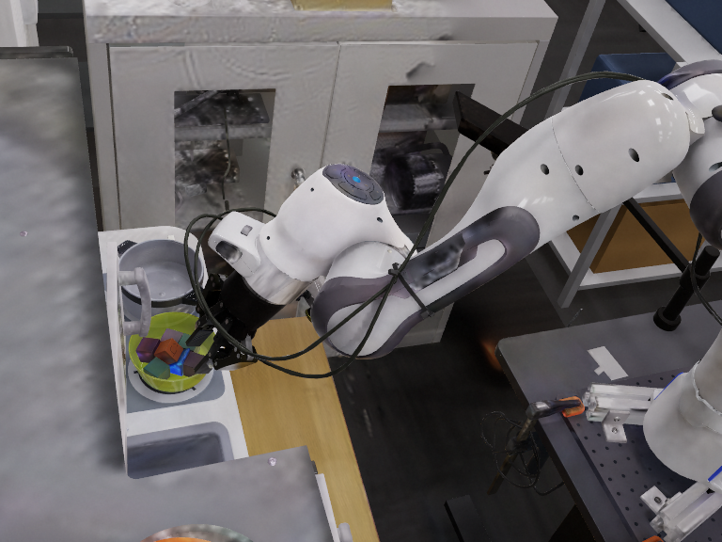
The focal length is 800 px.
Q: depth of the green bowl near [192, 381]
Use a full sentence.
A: The z-distance from the camera to the green bowl near [192, 381] is 42.3 inches.
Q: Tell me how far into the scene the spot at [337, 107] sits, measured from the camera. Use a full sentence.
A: From where the picture was taken, the spot at [337, 107] is about 64.0 inches away.
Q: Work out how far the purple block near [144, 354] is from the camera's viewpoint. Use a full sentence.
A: Seen from the camera, the purple block near [144, 354] lies at a depth of 43.3 inches.
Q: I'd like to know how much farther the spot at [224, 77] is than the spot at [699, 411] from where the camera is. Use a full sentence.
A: Compared with the spot at [699, 411], the spot at [224, 77] is farther from the lens by 14.1 inches.
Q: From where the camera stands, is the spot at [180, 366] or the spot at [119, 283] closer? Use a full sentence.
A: Between the spot at [119, 283] and the spot at [180, 366], the nearer to the camera turns out to be the spot at [119, 283].
